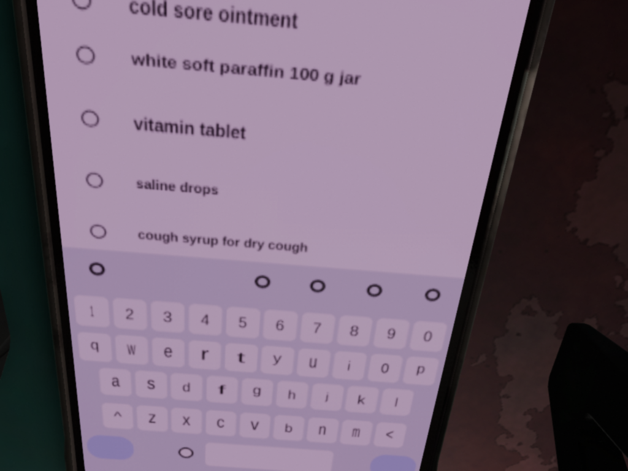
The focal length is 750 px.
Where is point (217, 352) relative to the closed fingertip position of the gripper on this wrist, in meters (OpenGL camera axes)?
(-0.013, -0.006, -0.018)

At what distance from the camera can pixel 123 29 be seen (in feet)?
0.353

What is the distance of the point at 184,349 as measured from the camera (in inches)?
5.45

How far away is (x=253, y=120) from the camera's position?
115 mm

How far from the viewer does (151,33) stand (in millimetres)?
108

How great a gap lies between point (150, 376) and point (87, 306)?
1.9 centimetres

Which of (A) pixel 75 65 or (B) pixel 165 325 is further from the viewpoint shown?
(B) pixel 165 325

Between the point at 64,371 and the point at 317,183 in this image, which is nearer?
the point at 317,183

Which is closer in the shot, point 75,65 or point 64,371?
point 75,65

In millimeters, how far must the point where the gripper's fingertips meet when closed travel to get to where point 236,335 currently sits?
19

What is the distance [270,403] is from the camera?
0.145 meters

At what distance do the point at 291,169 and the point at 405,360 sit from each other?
0.045 metres

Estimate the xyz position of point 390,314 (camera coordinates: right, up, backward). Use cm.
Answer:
(1.4, -1.4, -13.4)

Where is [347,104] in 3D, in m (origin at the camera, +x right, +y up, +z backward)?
(0.005, 0.020, -0.113)

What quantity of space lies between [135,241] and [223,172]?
2.0cm

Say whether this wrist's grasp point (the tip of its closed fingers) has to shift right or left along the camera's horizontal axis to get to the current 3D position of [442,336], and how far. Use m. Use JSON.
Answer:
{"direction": "right", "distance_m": 0.028}

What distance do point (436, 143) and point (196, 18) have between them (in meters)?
0.041

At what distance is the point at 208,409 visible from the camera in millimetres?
146

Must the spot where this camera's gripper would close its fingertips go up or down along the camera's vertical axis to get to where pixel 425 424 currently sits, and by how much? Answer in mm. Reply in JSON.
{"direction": "down", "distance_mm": 22}

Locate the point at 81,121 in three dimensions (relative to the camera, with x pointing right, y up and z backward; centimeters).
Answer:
(-3.6, 1.8, -11.5)

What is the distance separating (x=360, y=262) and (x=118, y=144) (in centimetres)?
4.4

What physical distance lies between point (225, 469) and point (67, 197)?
6.8 cm

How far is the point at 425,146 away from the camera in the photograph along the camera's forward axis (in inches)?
4.60

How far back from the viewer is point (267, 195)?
0.121 metres

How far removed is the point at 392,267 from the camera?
0.422 feet
